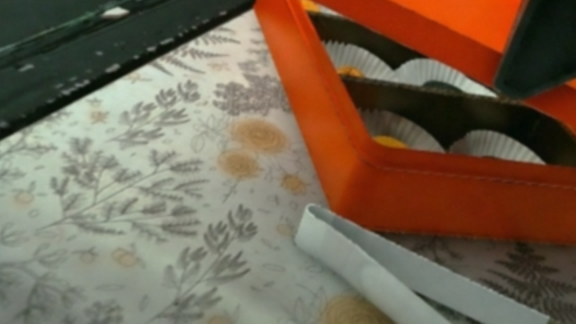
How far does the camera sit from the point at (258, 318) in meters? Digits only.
0.381
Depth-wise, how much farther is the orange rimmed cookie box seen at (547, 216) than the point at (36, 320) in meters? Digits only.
0.154
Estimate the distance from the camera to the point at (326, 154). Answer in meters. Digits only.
0.490
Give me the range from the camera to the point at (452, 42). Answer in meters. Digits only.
0.292
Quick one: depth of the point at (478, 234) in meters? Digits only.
0.490
